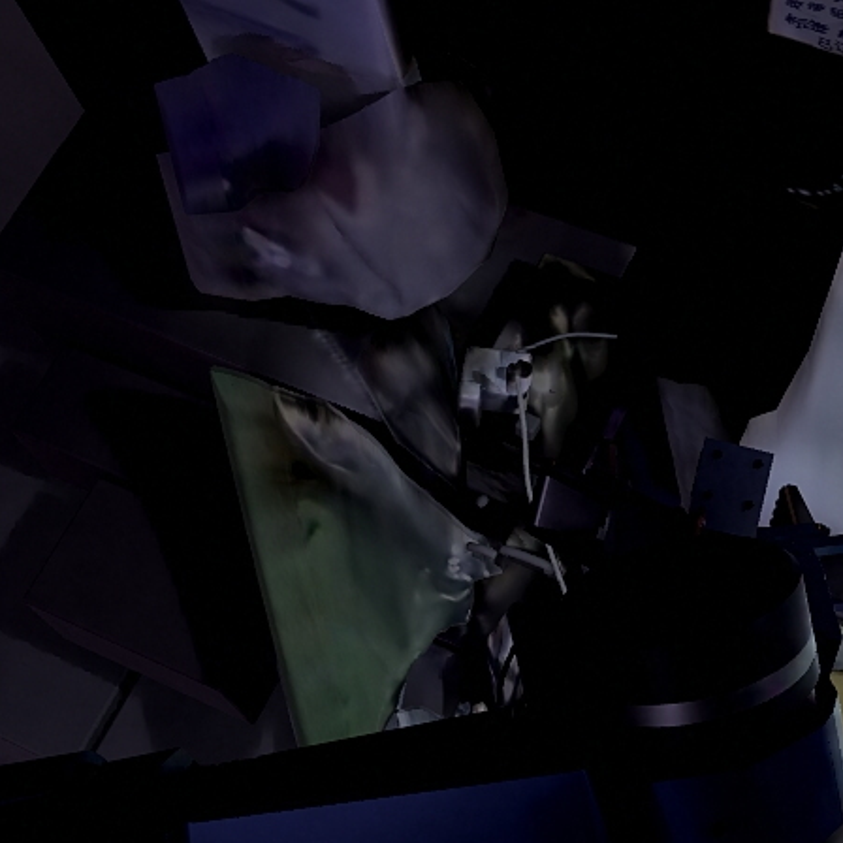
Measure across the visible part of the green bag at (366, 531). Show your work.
Physical size ~ 15.4 cm
Opposite edges: (254, 559), (449, 512)
Size in the image = sqrt((449 - 254)**2 + (559 - 512)**2) = 201 px
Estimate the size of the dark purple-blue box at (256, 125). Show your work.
Physical size ~ 11.5 cm
Opposite edges: (169, 148), (319, 110)
Size in the image = sqrt((319 - 169)**2 + (148 - 110)**2) = 155 px
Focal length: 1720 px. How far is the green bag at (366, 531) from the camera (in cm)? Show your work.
Depth = focal length * physical size / size in the image = 1720 * 15.4 / 201 = 131.8 cm
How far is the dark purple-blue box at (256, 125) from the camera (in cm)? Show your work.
Depth = focal length * physical size / size in the image = 1720 * 11.5 / 155 = 127.6 cm
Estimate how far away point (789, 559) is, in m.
0.429
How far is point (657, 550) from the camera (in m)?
0.454
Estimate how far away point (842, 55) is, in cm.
107.7
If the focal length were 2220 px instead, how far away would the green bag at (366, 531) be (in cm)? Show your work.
Depth = focal length * physical size / size in the image = 2220 * 15.4 / 201 = 170.1 cm
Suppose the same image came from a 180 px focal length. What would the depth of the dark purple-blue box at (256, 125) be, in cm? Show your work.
Depth = focal length * physical size / size in the image = 180 * 11.5 / 155 = 13.4 cm
